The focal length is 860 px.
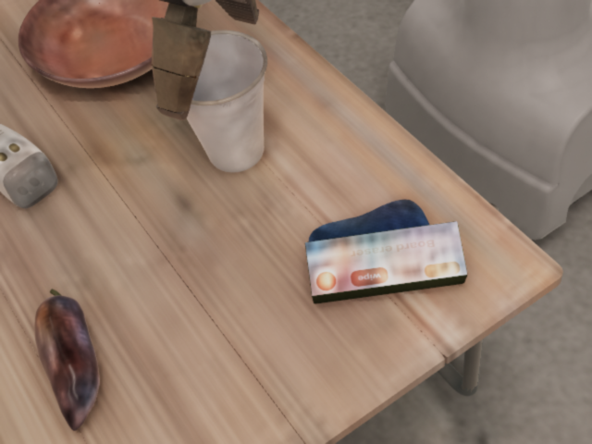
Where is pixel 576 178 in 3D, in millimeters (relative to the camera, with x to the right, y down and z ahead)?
(412, -65, 1266)

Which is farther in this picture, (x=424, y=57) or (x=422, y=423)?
(x=424, y=57)

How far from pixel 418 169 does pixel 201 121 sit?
23.3 cm

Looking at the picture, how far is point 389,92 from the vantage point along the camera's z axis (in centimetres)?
147.2

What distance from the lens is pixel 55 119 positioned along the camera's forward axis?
3.349ft

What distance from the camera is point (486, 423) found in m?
1.197

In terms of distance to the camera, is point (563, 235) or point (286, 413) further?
point (563, 235)

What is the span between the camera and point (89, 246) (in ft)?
2.945

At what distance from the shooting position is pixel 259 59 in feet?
2.859

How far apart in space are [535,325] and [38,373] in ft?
2.490

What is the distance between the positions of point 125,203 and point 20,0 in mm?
419

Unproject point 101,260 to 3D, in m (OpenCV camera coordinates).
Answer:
(-0.200, 0.039, 0.885)

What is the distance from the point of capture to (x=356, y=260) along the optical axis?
0.801 meters

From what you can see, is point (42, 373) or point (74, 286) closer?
point (42, 373)

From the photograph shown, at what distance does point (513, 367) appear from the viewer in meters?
1.243

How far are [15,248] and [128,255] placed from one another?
126 mm

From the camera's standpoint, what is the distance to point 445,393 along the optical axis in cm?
123.1

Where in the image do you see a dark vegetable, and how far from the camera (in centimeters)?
[63, 351], 77.2 centimeters
